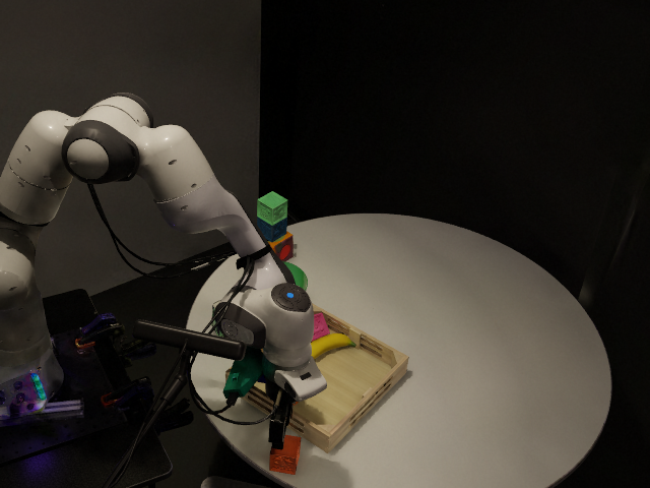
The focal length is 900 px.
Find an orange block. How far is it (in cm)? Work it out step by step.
Pixel: (286, 460)
Edges: (281, 472), (287, 435)
Size in the image = sqrt((287 - 281)^2 + (472 - 435)^2) = 37 px
Physical size ≈ 7.5 cm
Distance from the camera = focal length * physical size / size in the image = 900 * 7.5 / 37 = 182.4 cm
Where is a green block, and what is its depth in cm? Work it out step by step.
Pixel: (273, 215)
Edges: (257, 208), (287, 208)
Size in the image = 287 - 257 = 30 px
Physical size ≈ 7.5 cm
Distance from the camera = focal length * physical size / size in the image = 900 * 7.5 / 30 = 225.0 cm
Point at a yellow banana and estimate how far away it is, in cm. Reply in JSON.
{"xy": [341, 342], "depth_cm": 207.2}
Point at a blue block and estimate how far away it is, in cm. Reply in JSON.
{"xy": [281, 227], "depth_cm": 226.9}
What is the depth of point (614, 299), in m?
2.330
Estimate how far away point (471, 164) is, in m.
2.678
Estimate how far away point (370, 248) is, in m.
2.401
